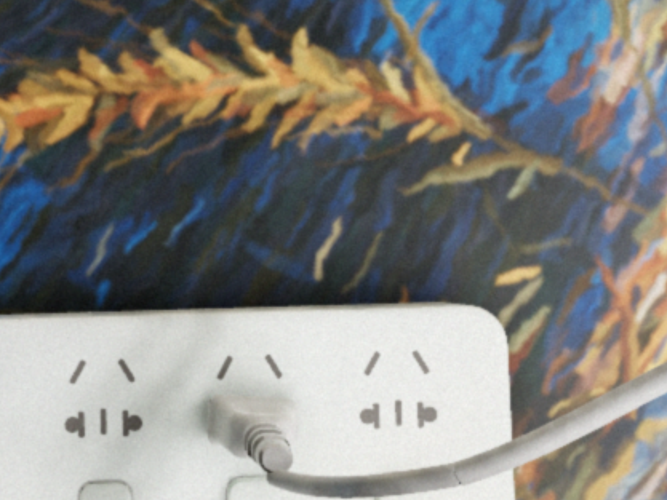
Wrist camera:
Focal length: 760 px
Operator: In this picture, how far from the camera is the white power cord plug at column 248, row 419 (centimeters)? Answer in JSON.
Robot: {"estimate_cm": 19.2}
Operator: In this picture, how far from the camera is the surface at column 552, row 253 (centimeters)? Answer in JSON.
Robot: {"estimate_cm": 27.0}
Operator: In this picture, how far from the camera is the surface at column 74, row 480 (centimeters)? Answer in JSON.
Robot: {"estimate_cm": 20.4}
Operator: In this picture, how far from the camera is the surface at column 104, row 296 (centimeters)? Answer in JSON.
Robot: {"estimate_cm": 23.6}
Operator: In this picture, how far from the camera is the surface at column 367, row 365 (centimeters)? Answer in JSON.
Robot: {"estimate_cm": 22.5}
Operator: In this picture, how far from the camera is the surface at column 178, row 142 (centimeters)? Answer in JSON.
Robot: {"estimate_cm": 24.3}
